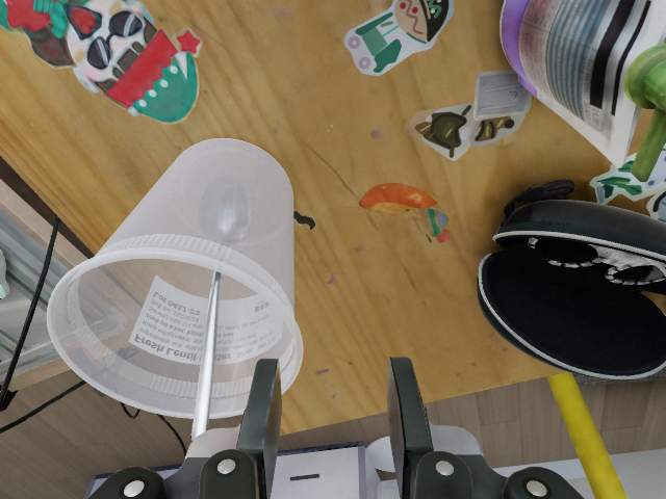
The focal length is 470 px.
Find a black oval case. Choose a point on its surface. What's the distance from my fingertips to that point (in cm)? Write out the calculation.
Where the fingertips would meet: pixel (334, 379), depth ≈ 15.2 cm
Black oval case: pixel (557, 319), depth ≈ 36.6 cm
Ahead = object depth − fingertip depth = 36.6 − 15.2 = 21.4 cm
Right of the fingertips ≈ 17.4 cm
Down from the fingertips ≈ 1.3 cm
Distance = √(ahead² + right² + down²) = √(21.4² + 17.4² + 1.3²) = 27.6 cm
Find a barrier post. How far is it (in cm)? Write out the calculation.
Location: (597, 480)
Opposite edges: (573, 443), (599, 432)
Size in pixels = √((599 − 573)² + (443 − 432)²) = 28 px
Actual size ≈ 6.4 cm
Distance = focal length × actual size ÷ size in pixels = 470 × 6.4 ÷ 28 = 107.4 cm
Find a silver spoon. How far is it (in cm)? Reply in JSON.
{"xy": [203, 389], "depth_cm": 25.7}
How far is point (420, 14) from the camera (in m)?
0.256
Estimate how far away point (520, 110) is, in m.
0.289
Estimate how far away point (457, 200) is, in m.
0.330
